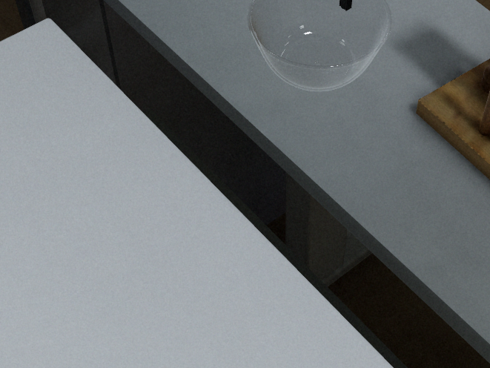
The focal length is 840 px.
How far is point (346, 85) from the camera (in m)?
0.536
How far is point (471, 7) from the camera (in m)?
0.582
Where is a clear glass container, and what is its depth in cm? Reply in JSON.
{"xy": [311, 58], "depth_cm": 54.8}
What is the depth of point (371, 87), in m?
0.535
